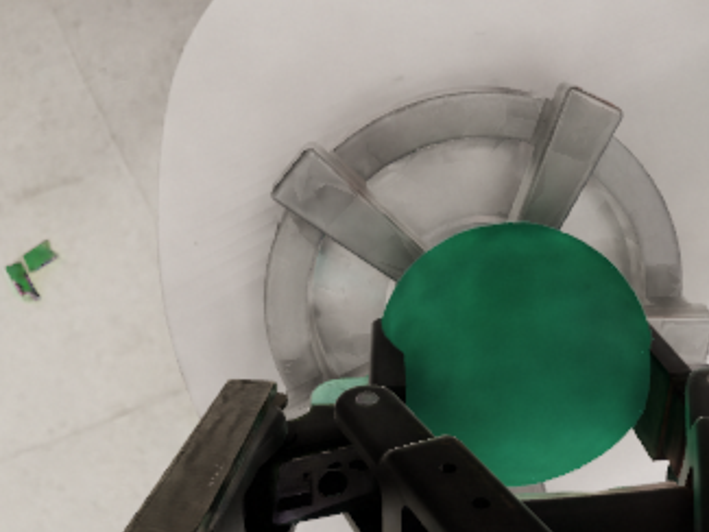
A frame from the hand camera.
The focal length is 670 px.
**Question:** Which has the larger distance to the camera, the green ball located at column 550, row 317 or point column 212, row 522?
Options: the green ball located at column 550, row 317 | point column 212, row 522
**Answer:** the green ball located at column 550, row 317

**Question:** From where this photo was taken, how far away is point column 670, row 33?
Options: 7 inches | 14 inches
**Answer:** 7 inches

**Question:** point column 681, row 456 or point column 461, row 520 nearer to camera
Options: point column 681, row 456 | point column 461, row 520
**Answer:** point column 461, row 520

